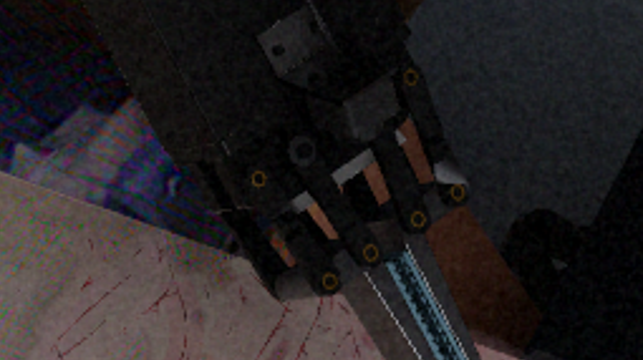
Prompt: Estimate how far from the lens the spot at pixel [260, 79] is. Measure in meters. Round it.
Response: About 1.2 m

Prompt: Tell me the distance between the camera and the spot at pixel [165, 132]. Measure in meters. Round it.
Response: About 1.3 m

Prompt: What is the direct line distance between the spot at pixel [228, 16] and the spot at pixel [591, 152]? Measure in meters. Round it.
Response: About 1.2 m

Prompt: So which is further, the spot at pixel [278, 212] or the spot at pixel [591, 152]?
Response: The spot at pixel [591, 152]

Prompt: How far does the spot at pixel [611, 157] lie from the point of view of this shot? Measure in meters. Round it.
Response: About 2.4 m

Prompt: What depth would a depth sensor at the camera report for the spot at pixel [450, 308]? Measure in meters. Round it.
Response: About 1.3 m

